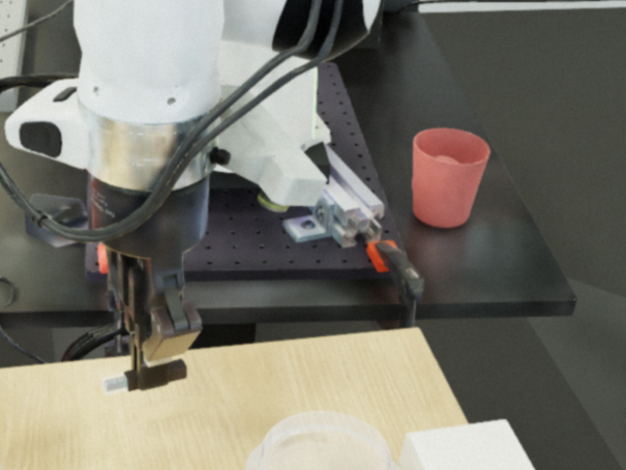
The actual distance between the surface at [465, 233] and the surface at [30, 55] is close to 0.6 meters.
The surface at [47, 314] lies at roughly 1.1 meters from the camera.
From the surface at [599, 421] to the surface at [47, 314] it is 1.3 meters.
From the lens, the red cup at [447, 208] is about 1.2 meters away.
A straight line from the surface at [2, 346] to the surface at [550, 265] would be 1.3 meters long.
